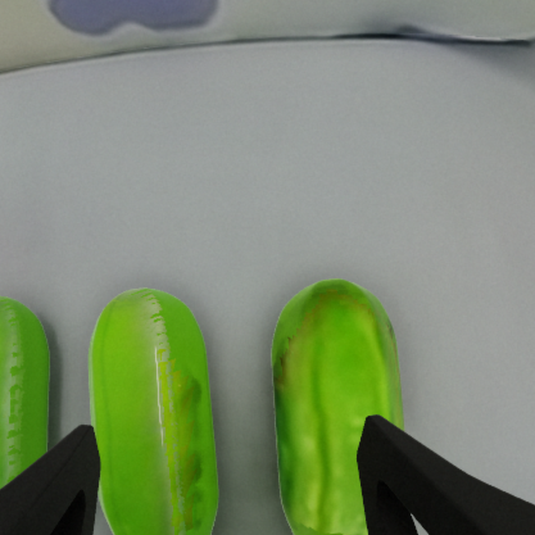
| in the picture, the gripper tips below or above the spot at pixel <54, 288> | below |
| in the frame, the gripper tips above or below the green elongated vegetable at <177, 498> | above |
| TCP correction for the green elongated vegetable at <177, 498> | left: 2 centimetres, down: 5 centimetres |
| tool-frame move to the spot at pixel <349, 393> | right: 4 centimetres, down: 2 centimetres, forward: 4 centimetres |
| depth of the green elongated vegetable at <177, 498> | 14 centimetres |
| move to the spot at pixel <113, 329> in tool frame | left: 4 centimetres, down: 1 centimetre, forward: 7 centimetres |
